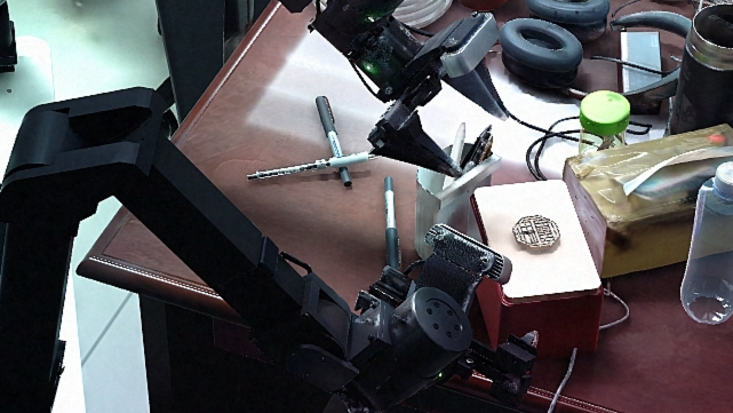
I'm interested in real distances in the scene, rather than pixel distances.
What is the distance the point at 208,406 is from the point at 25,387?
62.6 centimetres

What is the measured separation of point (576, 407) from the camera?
176.8 cm

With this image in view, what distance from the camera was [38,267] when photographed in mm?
1482

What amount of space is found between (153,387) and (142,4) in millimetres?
1381

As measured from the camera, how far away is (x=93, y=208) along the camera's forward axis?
1412 mm

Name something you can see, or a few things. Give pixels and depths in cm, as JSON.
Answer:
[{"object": "black headphones", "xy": [554, 14], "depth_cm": 211.3}, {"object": "rectangular box lid", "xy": [542, 209], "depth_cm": 183.0}, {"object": "clear water bottle", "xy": [723, 269], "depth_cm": 178.5}, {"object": "pen", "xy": [353, 159], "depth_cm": 198.0}]

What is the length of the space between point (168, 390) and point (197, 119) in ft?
0.95

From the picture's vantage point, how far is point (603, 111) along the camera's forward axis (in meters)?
1.95

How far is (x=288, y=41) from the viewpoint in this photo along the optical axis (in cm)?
215.1

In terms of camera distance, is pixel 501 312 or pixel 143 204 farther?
pixel 501 312

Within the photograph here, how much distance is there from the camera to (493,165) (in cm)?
186.1

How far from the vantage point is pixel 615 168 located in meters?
1.87

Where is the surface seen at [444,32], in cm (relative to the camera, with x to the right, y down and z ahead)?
(7.0, -15.6, 174.8)

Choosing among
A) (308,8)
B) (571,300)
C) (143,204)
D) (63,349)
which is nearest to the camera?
(143,204)

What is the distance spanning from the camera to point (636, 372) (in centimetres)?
179.9

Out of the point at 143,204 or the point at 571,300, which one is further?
the point at 571,300

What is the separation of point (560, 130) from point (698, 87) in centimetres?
16.5

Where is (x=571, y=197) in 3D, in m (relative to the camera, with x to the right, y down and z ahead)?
(0.201, -0.009, 1.906)
